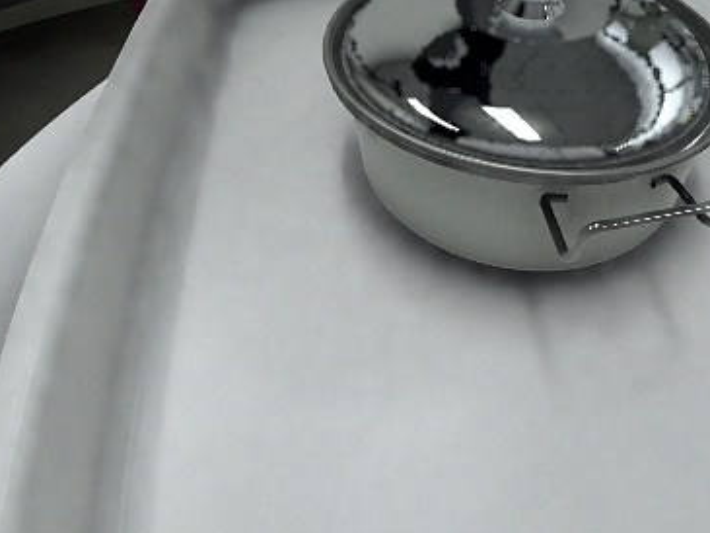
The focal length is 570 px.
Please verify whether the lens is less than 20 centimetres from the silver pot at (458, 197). yes
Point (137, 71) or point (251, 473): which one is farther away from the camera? point (137, 71)
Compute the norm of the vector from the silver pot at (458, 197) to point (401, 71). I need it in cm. 2.7 centimetres
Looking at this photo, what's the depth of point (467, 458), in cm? 10.2 centimetres
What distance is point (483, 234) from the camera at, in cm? 11.6 centimetres
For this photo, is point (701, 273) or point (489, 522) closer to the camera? point (489, 522)
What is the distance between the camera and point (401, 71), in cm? 10.8 centimetres
